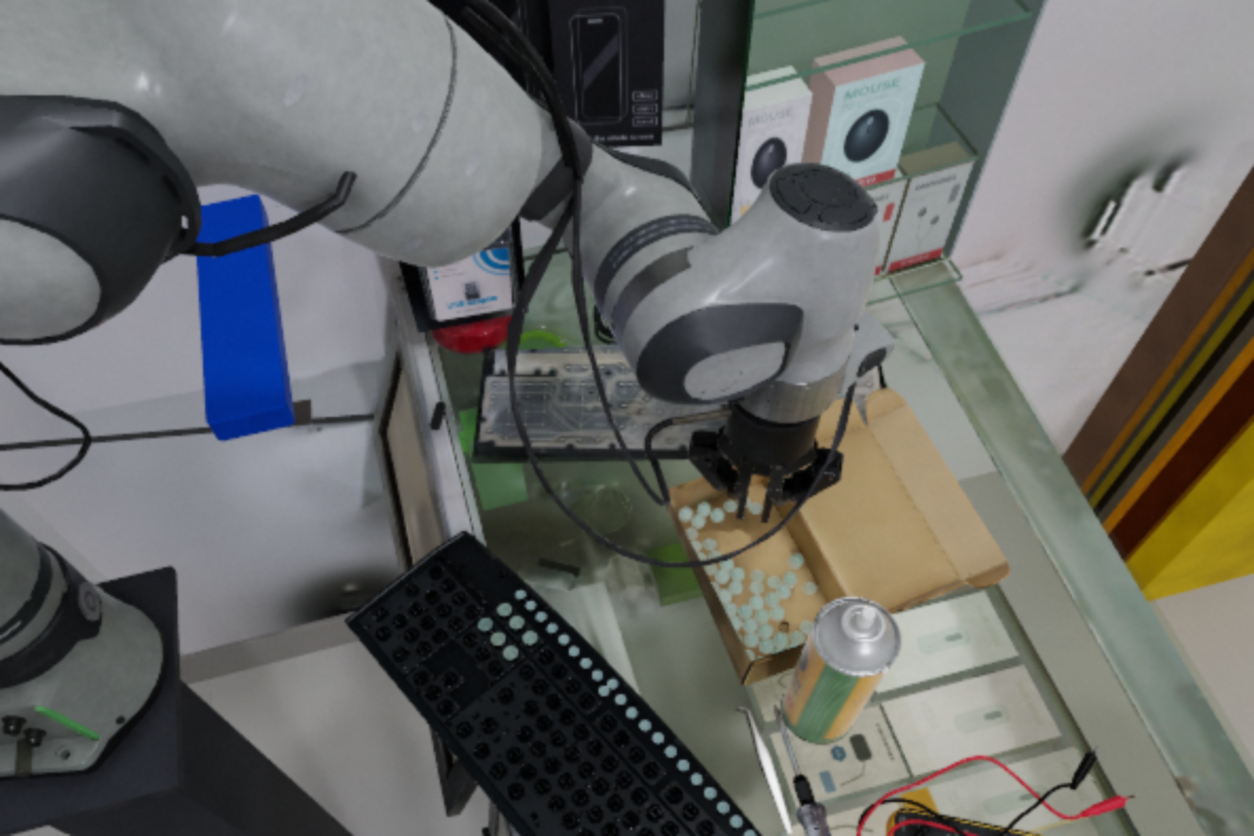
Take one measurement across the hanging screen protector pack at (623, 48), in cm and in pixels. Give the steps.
Physical span ≈ 9.7 cm
Edges: (551, 48), (664, 48)
Span in the image = 664 − 551 = 113 px
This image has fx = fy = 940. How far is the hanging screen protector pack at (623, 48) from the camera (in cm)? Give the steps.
Depth = focal length × physical span ÷ span in the image = 940 × 9.7 ÷ 113 = 80.7 cm
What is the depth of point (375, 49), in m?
0.373
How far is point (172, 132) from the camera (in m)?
0.364
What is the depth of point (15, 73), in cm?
32.9
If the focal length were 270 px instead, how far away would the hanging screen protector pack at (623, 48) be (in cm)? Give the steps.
Depth = focal length × physical span ÷ span in the image = 270 × 9.7 ÷ 113 = 23.2 cm
